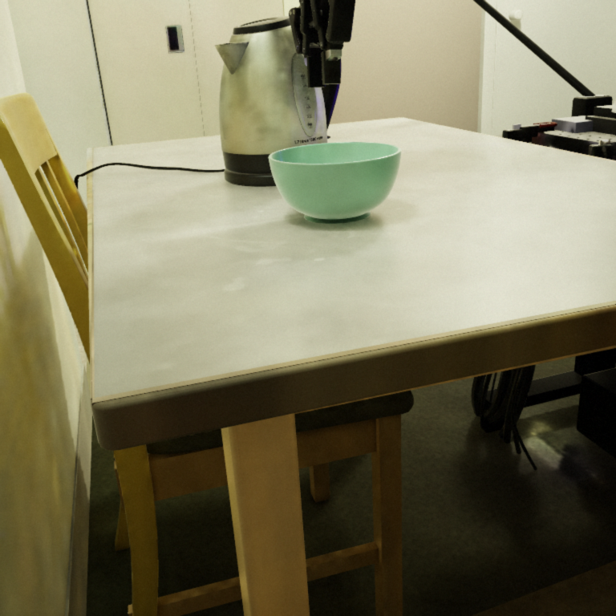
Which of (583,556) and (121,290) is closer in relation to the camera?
(121,290)

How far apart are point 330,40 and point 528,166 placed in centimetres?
37.7

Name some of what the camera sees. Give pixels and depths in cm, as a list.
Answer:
- mint green bowl [342,176]: 69.5 cm
- black power cord [193,170]: 109.8 cm

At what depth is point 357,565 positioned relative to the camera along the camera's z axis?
42.08 inches

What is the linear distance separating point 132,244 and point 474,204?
395mm

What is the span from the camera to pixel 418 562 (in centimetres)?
129.6

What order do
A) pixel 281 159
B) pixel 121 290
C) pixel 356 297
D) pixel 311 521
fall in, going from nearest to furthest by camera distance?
pixel 356 297 < pixel 121 290 < pixel 281 159 < pixel 311 521

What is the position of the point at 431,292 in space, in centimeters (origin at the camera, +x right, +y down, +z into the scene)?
(9.9, -1.2, 53.5)

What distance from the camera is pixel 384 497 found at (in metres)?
1.021

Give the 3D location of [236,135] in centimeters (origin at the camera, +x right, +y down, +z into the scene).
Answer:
(-10.1, -24.3, 94.9)

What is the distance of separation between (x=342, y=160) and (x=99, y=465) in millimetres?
1156

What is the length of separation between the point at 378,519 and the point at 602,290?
2.093ft

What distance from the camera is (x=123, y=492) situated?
89.6 cm

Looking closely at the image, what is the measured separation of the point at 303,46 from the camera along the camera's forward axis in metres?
0.846

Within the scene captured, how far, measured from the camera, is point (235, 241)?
0.707 metres

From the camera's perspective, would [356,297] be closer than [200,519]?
Yes

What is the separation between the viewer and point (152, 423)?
0.406 metres

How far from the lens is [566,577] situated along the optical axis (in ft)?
4.068
